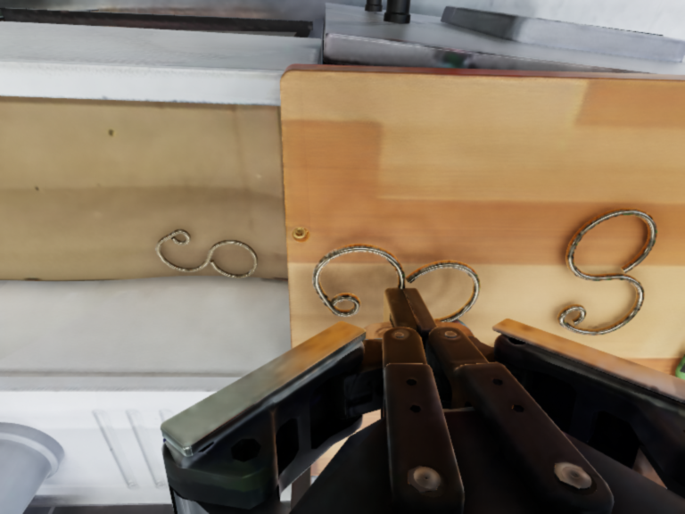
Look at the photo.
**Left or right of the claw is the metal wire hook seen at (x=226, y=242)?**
left

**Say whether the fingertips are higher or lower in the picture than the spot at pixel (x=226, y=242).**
lower

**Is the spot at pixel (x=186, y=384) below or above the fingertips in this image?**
below

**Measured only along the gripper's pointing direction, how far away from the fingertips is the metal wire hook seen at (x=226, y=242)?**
12.2 cm

